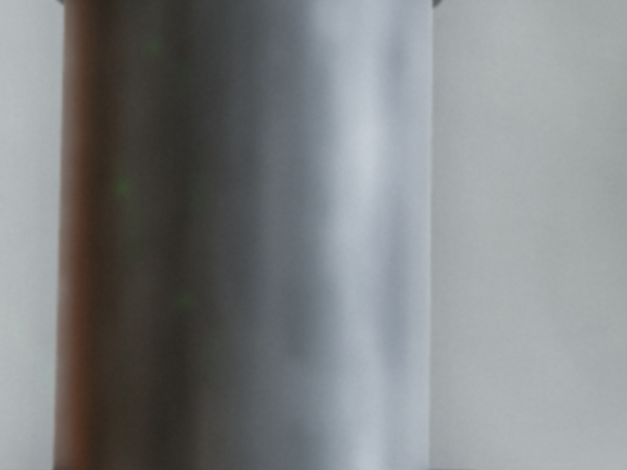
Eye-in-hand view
What's the distance from my viewpoint to the salt shaker located at (240, 370) in centimetres?
=> Somewhere near 10.2 centimeters.
What's the z-distance of the point at (6, 342) from the camera in centimetres?
=> 14.9 centimeters or so.
distance the point at (16, 142) and the salt shaker located at (240, 370)
(Unit: centimetres)
=> 5.8 centimeters
Along the camera's optical axis, how much farther is the point at (16, 142) than the point at (412, 280) in centimetres?
=> 3.9 centimeters, approximately.
Depth reading at the point at (29, 21) in centimetres?
=> Estimated at 14.9 centimeters.
